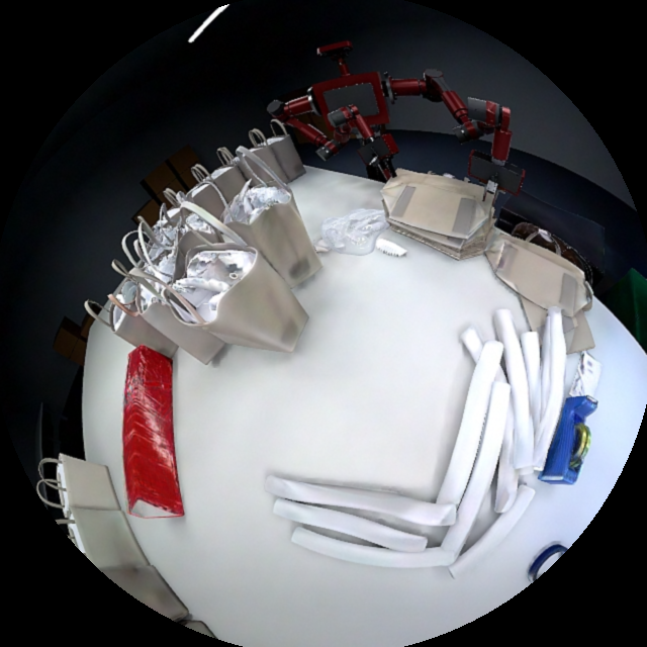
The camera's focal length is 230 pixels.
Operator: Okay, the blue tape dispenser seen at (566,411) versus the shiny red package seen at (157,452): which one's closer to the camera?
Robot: blue tape dispenser
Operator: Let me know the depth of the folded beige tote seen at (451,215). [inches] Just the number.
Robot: 22.6
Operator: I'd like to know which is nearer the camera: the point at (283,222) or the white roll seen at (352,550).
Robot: white roll seen at (352,550)
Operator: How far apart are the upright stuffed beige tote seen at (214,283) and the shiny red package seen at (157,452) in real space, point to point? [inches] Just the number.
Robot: 24.0
